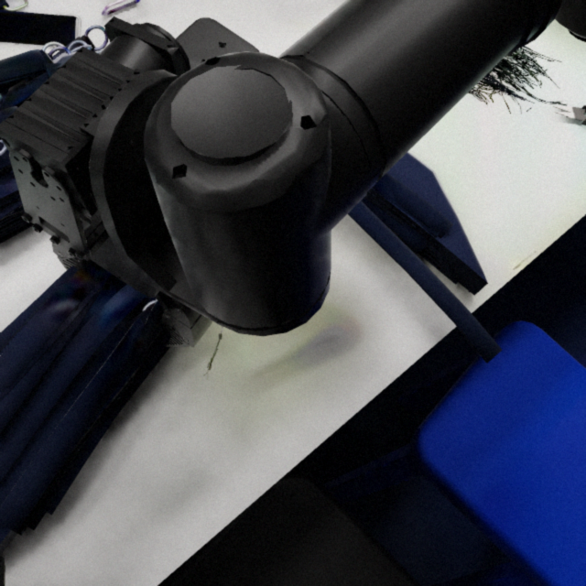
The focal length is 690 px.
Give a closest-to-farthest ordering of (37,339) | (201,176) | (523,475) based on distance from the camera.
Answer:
(201,176)
(37,339)
(523,475)

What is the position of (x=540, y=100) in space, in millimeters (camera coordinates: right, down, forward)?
(276, -215, 775)

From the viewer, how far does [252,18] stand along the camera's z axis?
0.734 m

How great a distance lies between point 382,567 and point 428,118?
0.775 m

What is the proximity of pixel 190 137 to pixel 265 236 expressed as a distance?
48 millimetres

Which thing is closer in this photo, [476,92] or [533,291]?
[476,92]

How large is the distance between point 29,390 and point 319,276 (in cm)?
25.5

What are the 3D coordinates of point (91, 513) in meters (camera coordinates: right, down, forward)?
(-0.148, 0.161, 0.507)

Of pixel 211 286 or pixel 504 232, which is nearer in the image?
pixel 211 286

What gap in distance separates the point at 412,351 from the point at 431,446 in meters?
0.310

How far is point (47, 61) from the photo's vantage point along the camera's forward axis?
567 millimetres

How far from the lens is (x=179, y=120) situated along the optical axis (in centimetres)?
26.6

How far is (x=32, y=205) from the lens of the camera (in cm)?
36.3

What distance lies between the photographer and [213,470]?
0.538 m

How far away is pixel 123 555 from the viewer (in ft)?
1.642

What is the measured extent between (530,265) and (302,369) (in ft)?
3.796

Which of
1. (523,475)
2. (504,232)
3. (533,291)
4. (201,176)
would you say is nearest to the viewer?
(201,176)

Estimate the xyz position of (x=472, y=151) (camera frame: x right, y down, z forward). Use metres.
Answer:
(0.188, -0.148, 0.725)

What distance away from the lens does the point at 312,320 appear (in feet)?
1.993

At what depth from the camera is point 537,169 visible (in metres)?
0.733

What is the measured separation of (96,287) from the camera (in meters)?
0.520

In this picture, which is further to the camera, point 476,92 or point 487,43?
point 476,92

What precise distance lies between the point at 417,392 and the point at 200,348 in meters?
0.798
